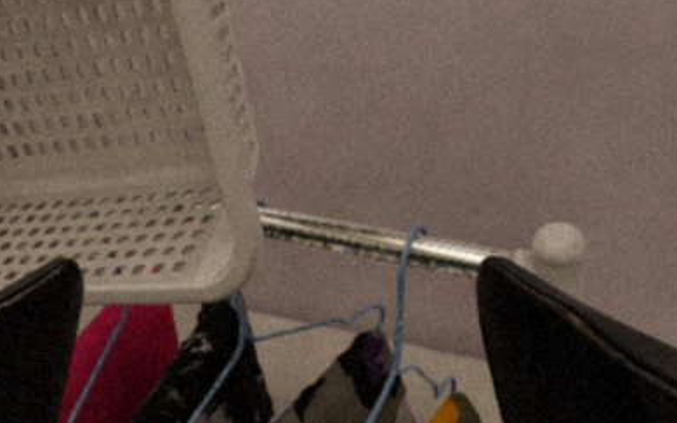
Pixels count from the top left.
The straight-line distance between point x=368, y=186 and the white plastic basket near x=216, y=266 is 55cm.
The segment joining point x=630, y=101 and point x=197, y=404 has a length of 50cm.
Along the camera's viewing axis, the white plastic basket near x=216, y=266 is 33cm out.
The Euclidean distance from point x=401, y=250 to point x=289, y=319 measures 67cm.
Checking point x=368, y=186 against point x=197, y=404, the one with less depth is point x=197, y=404.
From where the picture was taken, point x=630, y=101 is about 69cm away.
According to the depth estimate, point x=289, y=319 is 105cm from the camera.
